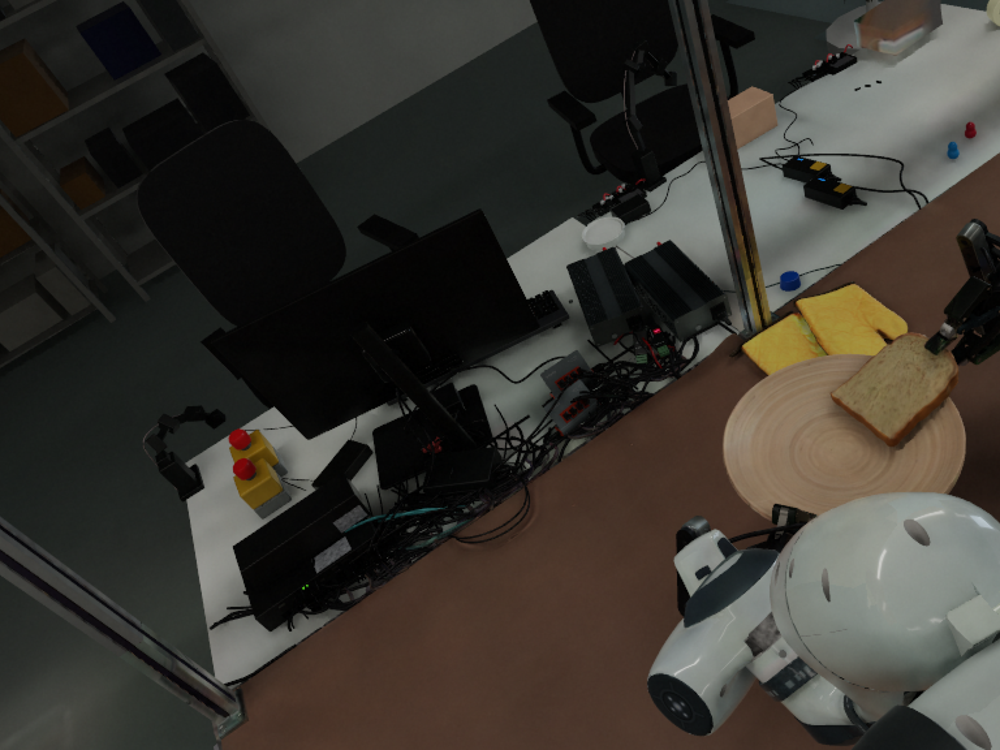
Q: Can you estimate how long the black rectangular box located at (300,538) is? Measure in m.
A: It comes to about 0.26 m.
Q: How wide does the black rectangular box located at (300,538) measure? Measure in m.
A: It's about 0.16 m across.
